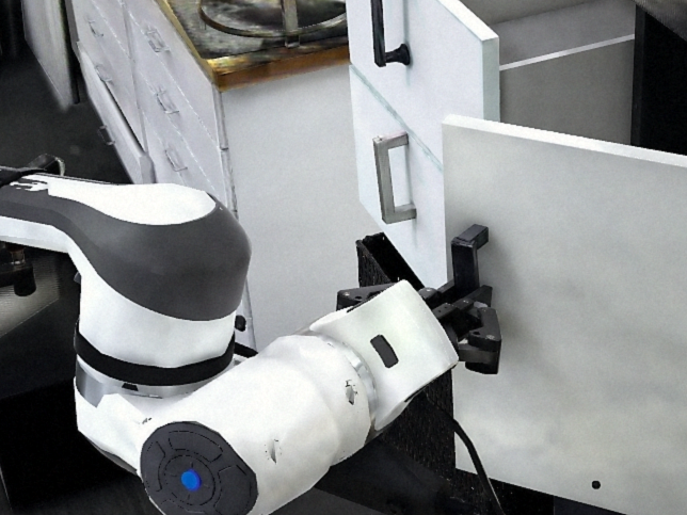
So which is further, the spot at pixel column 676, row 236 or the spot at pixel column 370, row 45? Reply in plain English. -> The spot at pixel column 370, row 45 is farther.
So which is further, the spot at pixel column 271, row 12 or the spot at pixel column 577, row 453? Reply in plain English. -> The spot at pixel column 271, row 12 is farther.
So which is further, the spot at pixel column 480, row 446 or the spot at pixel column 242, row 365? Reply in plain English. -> The spot at pixel column 480, row 446 is farther.
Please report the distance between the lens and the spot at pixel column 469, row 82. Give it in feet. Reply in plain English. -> Roughly 4 feet.
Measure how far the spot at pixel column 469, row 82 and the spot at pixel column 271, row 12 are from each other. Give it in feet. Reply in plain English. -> I get 6 feet.
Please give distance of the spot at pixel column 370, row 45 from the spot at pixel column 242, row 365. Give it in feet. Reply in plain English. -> Around 2 feet.
